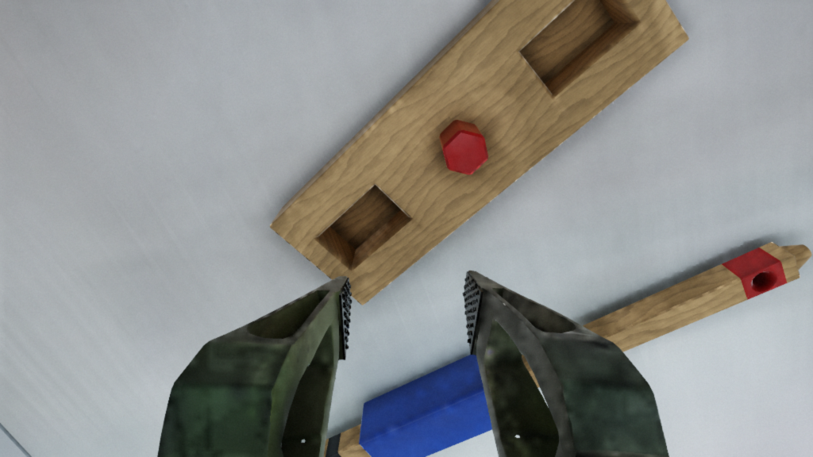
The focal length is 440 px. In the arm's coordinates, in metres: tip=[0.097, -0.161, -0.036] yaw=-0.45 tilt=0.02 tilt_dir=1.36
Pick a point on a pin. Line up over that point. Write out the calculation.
Pin: pixel (464, 159)
Where the gripper would land: (407, 223)
Gap right in the image ≈ 0.022 m
Gap up in the image ≈ 0.039 m
Image right, in the arm's axes = (cos(yaw), sin(yaw)) = (cos(-0.45), sin(-0.45)) = (0.900, -0.435)
Image up, in the arm's axes = (-sin(yaw), cos(yaw)) = (0.435, 0.900)
Move = gap right · image right + gap up · image up = 0.022 · (0.900, -0.435) + 0.039 · (0.435, 0.900) = (0.037, 0.026) m
New position = tip + move = (0.097, -0.161) + (0.037, 0.026) = (0.134, -0.135) m
Length of the move = √(0.037² + 0.026²) = 0.045 m
Lined up to begin with (within 0.02 m)? 0.045 ≥ 0.02, so no
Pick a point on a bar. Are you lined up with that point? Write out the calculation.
Bar: pixel (777, 262)
Where the gripper would land: (407, 223)
Gap right in the image ≈ 0.188 m
Gap up in the image ≈ -0.021 m
Image right, in the arm's axes = (cos(yaw), sin(yaw)) = (cos(-0.45), sin(-0.45)) = (0.900, -0.435)
Image up, in the arm's axes = (-sin(yaw), cos(yaw)) = (0.435, 0.900)
Move = gap right · image right + gap up · image up = 0.188 · (0.900, -0.435) + (-0.021) · (0.435, 0.900) = (0.160, -0.101) m
New position = tip + move = (0.097, -0.161) + (0.160, -0.101) = (0.257, -0.262) m
Length of the move = √(0.160² + (-0.101)²) = 0.189 m
Lined up (within 0.02 m)? 0.189 ≥ 0.02, so no
